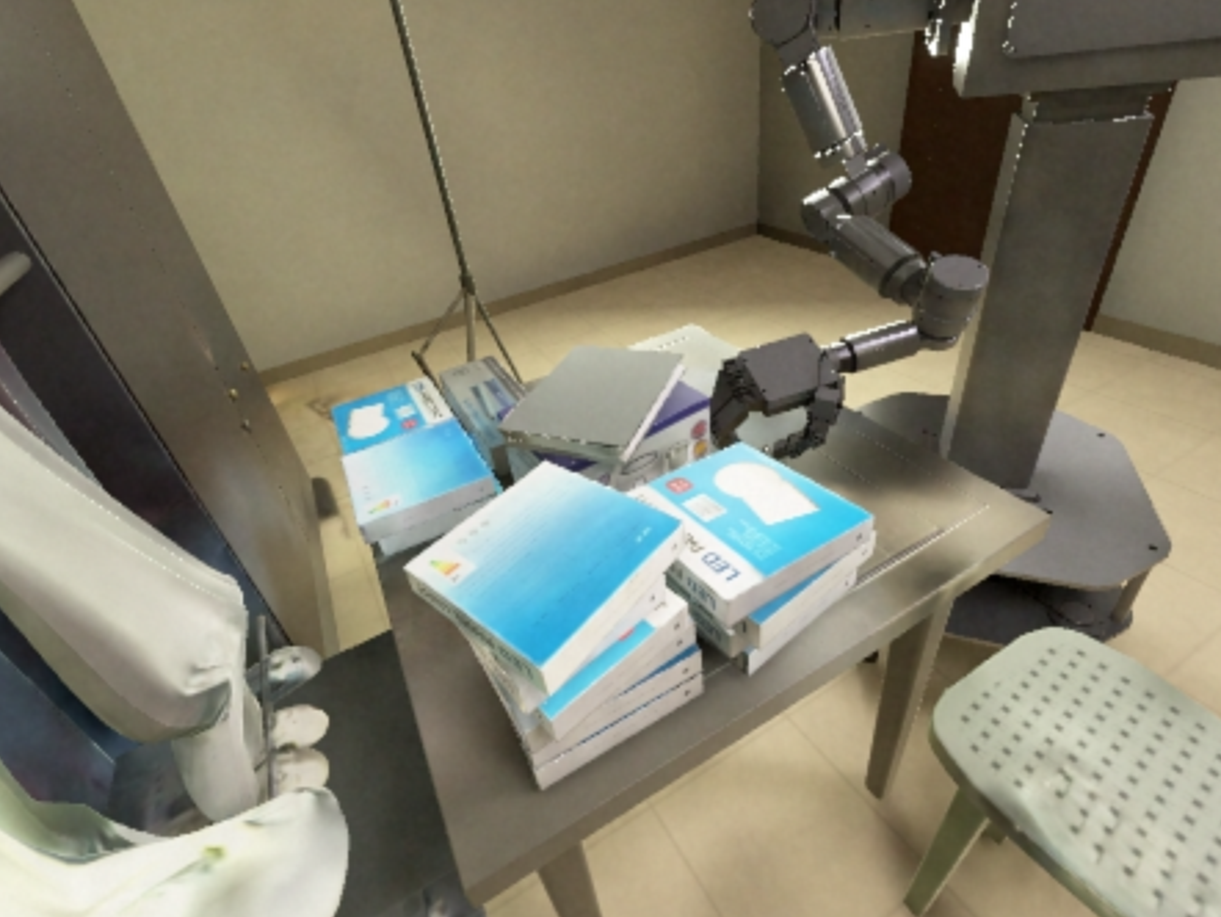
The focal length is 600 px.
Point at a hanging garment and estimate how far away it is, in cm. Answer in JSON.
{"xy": [87, 609], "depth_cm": 46.8}
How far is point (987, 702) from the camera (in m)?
0.735
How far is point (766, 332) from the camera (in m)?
2.699
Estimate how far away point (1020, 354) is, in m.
0.978
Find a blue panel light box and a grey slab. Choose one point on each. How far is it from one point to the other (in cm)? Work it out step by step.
Blue panel light box: pixel (410, 484), depth: about 79.6 cm
Grey slab: pixel (603, 388), depth: about 71.3 cm
Difference in the image plane: about 28.5 cm
Depth difference = 79.6 - 71.3 = 8.3 cm
Straight-line distance = sqrt(difference in the image plane^2 + depth difference^2) = sqrt(28.5^2 + 8.3^2) = 29.7 cm
